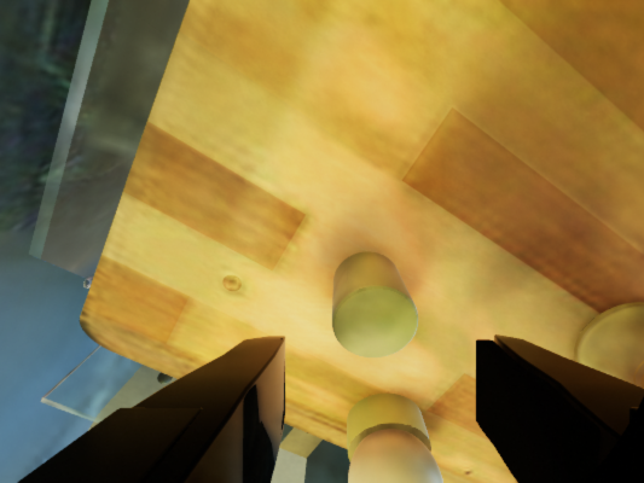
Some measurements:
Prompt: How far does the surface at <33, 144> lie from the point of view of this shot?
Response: 13.7 centimetres

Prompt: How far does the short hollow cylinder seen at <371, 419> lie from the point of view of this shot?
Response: 12.1 centimetres

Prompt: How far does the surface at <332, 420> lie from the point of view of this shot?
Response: 14.0 centimetres

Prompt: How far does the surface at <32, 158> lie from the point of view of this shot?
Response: 14.0 centimetres

